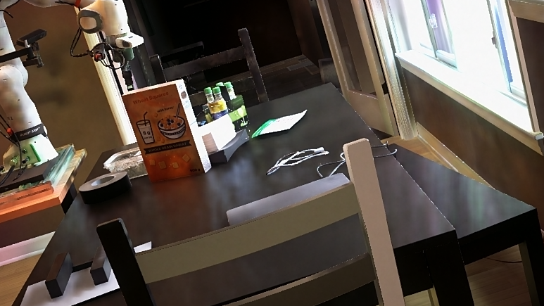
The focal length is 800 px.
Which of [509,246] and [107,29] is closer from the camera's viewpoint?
[509,246]

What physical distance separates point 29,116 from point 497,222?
1805 millimetres

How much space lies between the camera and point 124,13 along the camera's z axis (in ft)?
9.29

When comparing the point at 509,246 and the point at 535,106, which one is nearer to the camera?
the point at 509,246

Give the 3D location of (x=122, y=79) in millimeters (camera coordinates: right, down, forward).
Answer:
(-866, -425, 4705)

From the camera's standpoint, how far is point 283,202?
1.88 m

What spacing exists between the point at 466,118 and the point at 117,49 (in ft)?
5.11

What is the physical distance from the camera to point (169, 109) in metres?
2.39

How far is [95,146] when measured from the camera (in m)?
4.64

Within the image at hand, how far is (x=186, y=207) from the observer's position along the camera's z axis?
84.08 inches

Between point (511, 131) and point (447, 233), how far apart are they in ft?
4.84

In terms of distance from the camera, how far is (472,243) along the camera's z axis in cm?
220.8

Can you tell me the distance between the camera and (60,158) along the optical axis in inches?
128.57

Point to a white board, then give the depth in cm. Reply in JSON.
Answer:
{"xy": [43, 295], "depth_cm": 179.8}

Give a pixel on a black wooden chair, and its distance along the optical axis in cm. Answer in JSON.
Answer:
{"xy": [250, 60], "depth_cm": 321.1}

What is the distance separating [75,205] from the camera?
2.51m

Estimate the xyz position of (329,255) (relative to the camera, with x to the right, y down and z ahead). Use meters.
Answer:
(0.110, 0.198, 1.551)

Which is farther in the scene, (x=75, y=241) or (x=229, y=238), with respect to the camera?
(x=75, y=241)

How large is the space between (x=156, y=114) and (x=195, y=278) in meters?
0.87

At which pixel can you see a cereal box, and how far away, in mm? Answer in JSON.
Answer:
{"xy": [157, 108], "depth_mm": 2400}
